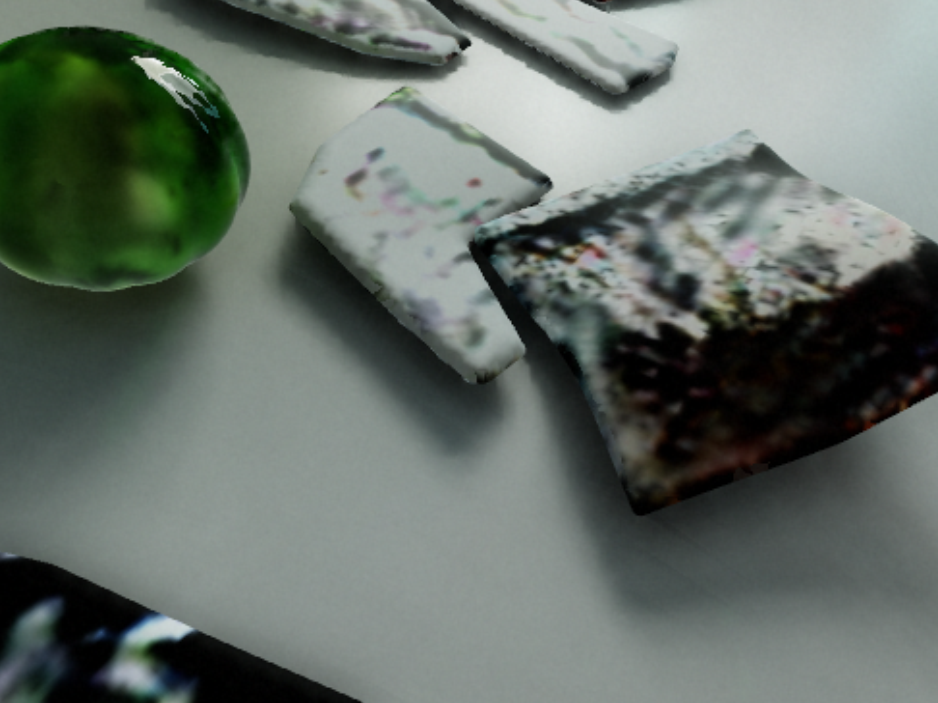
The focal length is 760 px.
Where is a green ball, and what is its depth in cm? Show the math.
Pixel: (27, 124)
Edges: (91, 27), (91, 291)
Size in the image = 291 − 27 = 264 px
Real size ≈ 5.5 cm
Distance from the camera = focal length × real size / size in the image = 760 × 5.5 / 264 = 15.8 cm
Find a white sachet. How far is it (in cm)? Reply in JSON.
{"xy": [541, 20], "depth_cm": 31.0}
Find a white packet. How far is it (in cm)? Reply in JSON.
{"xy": [408, 145], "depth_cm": 22.6}
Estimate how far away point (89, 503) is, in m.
0.14
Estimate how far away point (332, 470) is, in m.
0.15
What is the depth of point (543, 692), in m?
0.13
